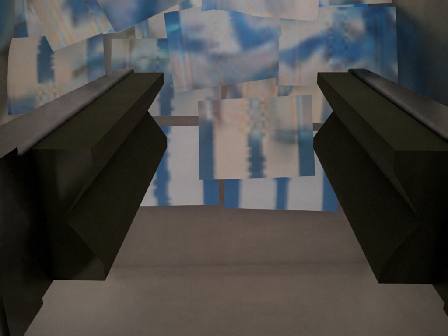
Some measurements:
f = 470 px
The real-world width of the small striped packet seen at x=243, y=140 is close to 2 cm.
Measured along its longest side, the small striped packet seen at x=243, y=140 is about 3 cm.
